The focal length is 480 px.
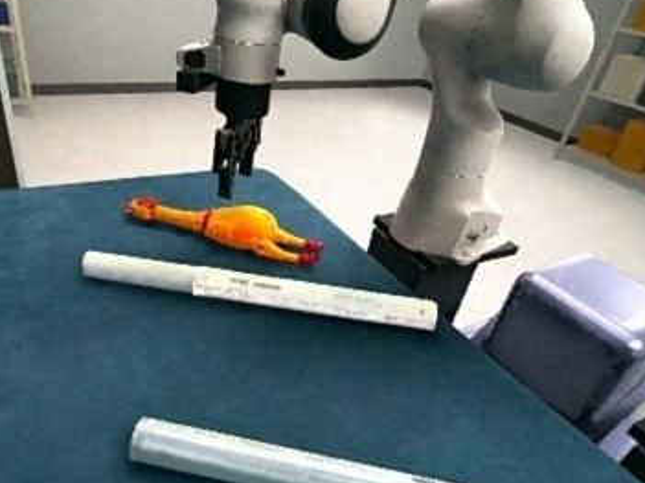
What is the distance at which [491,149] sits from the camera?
766 millimetres

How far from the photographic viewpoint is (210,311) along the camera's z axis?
620mm

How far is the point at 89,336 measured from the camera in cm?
54.0

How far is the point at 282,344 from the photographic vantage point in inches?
23.33

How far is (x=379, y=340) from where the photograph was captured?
63.4 cm

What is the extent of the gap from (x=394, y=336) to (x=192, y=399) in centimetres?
28.2

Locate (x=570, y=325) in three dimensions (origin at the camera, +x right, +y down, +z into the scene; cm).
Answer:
(36.3, 13.0, 74.4)

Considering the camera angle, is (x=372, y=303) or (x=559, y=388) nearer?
(x=372, y=303)

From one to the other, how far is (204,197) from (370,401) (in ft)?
1.707

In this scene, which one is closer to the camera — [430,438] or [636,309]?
[430,438]

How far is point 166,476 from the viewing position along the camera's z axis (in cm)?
41.5

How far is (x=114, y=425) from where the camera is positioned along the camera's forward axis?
0.449 meters

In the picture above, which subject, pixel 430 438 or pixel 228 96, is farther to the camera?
pixel 228 96

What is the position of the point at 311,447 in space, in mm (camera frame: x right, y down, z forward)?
(-14, 210, 473)

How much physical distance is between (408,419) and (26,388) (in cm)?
41.0

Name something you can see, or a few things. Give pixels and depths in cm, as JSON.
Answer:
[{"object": "long white tube", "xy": [416, 309], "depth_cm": 65.0}, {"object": "shiny silvery roll", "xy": [217, 465], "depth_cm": 40.5}, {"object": "yellow rubber chicken", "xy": [230, 224], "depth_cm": 73.4}]

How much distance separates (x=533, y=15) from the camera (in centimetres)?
63.7

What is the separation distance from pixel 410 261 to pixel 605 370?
317 millimetres
